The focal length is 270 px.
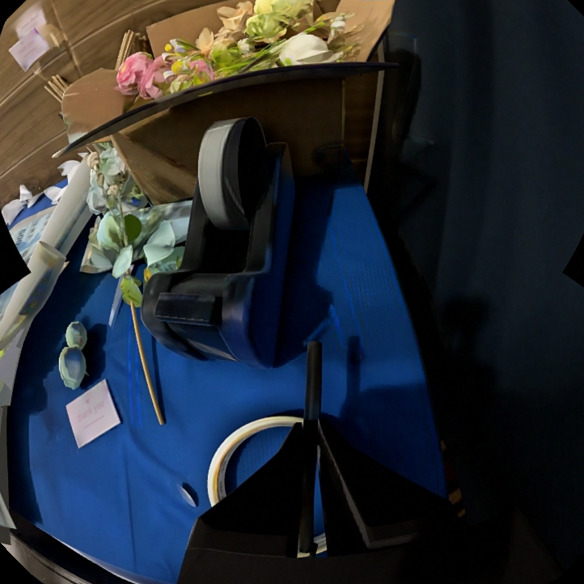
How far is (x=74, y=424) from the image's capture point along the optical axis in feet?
0.510

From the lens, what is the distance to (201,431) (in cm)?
15.4

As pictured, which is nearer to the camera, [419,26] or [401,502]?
[401,502]

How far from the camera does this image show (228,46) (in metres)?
0.179

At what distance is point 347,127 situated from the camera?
37.3cm

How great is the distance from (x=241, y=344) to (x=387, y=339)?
10.0cm

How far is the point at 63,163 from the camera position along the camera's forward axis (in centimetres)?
31.7

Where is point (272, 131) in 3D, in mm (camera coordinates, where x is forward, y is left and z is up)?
(203, 17, 137)

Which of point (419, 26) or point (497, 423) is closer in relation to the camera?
point (419, 26)

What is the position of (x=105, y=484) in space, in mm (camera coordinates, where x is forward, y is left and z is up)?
(134, 142, -148)

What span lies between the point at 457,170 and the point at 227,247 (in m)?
0.219

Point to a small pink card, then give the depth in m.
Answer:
(99,403), 0.164 m

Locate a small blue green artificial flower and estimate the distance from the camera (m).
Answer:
(77, 369), 0.158 m

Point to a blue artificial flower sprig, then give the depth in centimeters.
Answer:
[123,233], 20.1 centimeters

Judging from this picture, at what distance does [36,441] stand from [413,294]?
519mm

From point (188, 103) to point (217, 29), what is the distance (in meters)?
0.167

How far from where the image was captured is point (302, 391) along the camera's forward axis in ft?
0.530

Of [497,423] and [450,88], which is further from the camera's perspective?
[497,423]

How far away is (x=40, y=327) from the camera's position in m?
0.205

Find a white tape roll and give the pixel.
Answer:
(232, 441)

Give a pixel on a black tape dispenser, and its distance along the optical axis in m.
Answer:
(203, 298), 0.112 m

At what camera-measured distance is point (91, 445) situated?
14.9 cm
